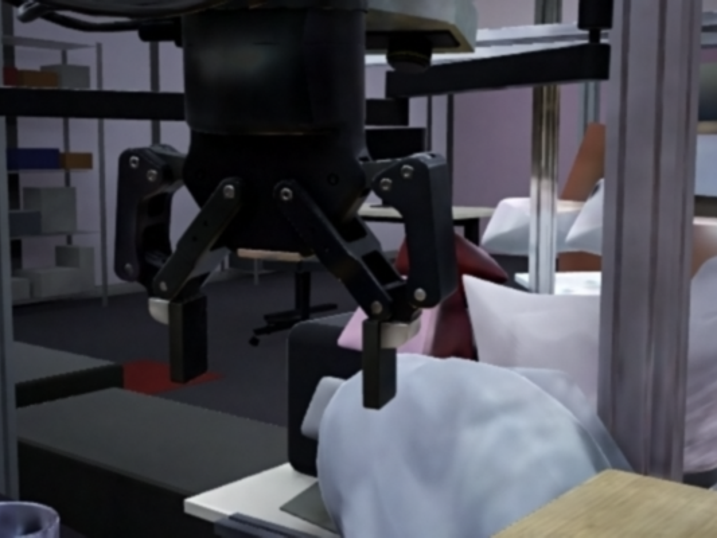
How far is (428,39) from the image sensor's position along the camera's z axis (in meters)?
0.446

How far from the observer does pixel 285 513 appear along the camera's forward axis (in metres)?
1.375

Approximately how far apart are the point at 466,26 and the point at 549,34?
773mm

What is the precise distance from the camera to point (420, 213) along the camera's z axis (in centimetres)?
37.0

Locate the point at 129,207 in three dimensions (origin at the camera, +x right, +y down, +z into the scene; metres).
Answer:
(-0.099, -0.027, 0.421)

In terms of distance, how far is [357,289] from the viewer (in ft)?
1.268

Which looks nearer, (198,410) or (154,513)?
(154,513)

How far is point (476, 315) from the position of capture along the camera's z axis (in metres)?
1.139

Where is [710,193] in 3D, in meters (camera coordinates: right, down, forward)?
(0.743, -0.160, 2.055)

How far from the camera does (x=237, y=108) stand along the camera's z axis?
36.6 centimetres

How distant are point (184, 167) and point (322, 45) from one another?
0.280ft

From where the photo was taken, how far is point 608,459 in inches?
36.51

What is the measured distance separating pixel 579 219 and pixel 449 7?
948mm

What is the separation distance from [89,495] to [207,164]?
5.526 feet

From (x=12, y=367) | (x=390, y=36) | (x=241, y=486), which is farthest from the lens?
(x=12, y=367)

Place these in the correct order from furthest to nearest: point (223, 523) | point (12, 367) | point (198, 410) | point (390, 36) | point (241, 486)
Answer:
point (198, 410), point (12, 367), point (241, 486), point (223, 523), point (390, 36)

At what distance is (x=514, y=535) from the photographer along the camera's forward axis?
0.709 m

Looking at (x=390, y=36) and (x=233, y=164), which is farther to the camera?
(x=390, y=36)

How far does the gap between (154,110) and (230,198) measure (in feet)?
1.992

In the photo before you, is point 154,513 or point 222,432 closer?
point 154,513

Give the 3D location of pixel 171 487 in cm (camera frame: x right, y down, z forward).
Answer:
(-34.6, 40.5, 179.5)

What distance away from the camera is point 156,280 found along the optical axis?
423 mm

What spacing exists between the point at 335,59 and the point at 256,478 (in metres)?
1.234
